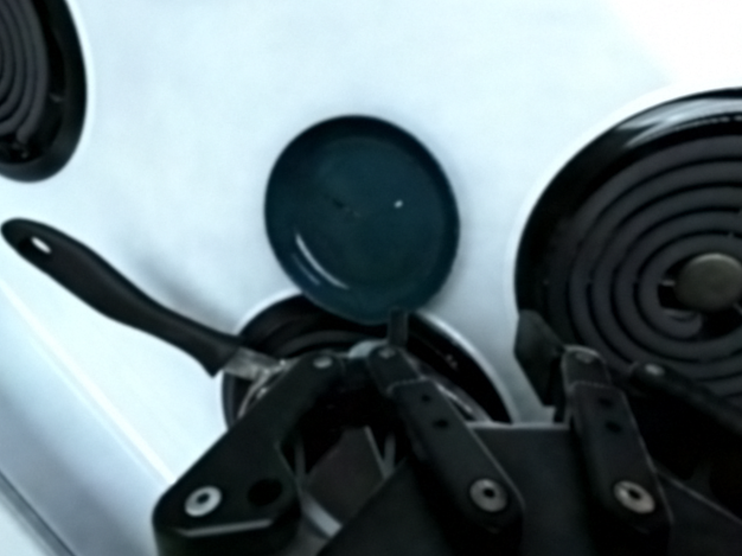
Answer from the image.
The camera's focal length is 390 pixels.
1. How much farther forward along the tool axis is the dark teal dish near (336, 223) than the fingertips? Reply in plain English.
Roughly 99 millimeters.
2. How far forward along the approach axis does the black frying pan near (136, 311) sit relative to the gripper's fingertips? Reply in plain English.
Something like 54 millimeters.
3. remaining end effector advance to the point at (312, 70)? Reply in plain English.
About 105 millimeters.
4. I'm aiming for the black frying pan near (136, 311): left or right from here? Reply in plain English.
Pretty sure it's left.
5. What left/right and up/down correction puts the dark teal dish dead ahead of the jaws? Reply in plain English.
Move 66 millimeters to the left and 29 millimeters up.
6. I need to line up with the point at (312, 70). How far sideways? Reply in plain English.
About 77 millimeters to the left, I think.
